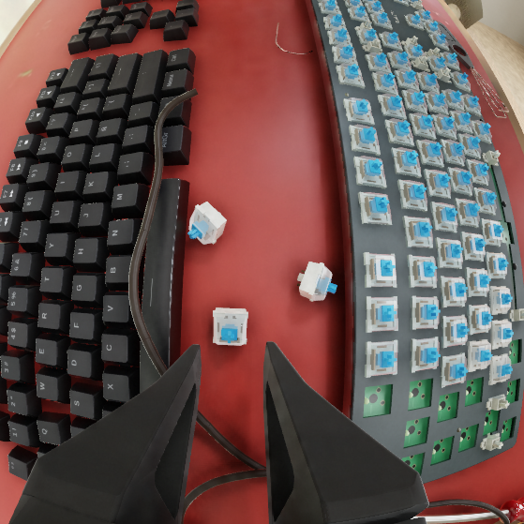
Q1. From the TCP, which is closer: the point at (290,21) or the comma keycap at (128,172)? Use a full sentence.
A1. Of the point at (290,21) and the comma keycap at (128,172), the fingers are closer to the comma keycap at (128,172).

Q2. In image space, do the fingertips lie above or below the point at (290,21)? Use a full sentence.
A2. The fingertips appear below the point at (290,21) in the 2D image.

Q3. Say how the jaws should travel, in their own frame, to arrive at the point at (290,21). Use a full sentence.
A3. Measured from the fingertips in the gripper's own frame, the point at (290,21) lies 1.5 in to the right, 6.7 in up and 6.8 in forward.

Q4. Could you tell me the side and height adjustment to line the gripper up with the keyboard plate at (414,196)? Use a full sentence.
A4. Relative to where the gripper currently aims, the keyboard plate lies 3.3 in to the right and 2.1 in up.

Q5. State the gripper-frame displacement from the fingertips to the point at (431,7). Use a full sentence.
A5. Your fingertips get to the point at (431,7) if you move the hand 8.7 in to the right, 10.0 in up and 9.6 in forward.

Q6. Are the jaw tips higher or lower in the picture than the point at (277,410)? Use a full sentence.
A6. In the picture, the jaw tips appear higher than the point at (277,410).

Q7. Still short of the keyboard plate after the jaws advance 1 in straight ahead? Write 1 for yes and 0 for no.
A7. 1

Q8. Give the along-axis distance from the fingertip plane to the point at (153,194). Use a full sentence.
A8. The forward distance from the fingertips along the approach axis to the point at (153,194) is 1.9 in.

